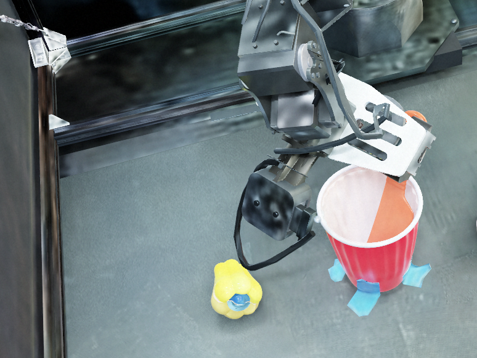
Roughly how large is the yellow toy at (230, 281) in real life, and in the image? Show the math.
Real span ≈ 4.3 cm
Opposite edges: (215, 282), (256, 281)
Span in pixels = √((256 − 215)² + (282 − 281)²) = 41 px
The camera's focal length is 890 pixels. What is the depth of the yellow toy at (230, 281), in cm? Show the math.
Distance = focal length × real span ÷ span in pixels = 890 × 4.3 ÷ 41 = 93.3 cm
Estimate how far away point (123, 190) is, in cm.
108.7
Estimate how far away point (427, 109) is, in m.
1.060
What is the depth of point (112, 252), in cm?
103.2
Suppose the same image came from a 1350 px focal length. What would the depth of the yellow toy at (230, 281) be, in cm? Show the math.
Distance = focal length × real span ÷ span in pixels = 1350 × 4.3 ÷ 41 = 141.6 cm
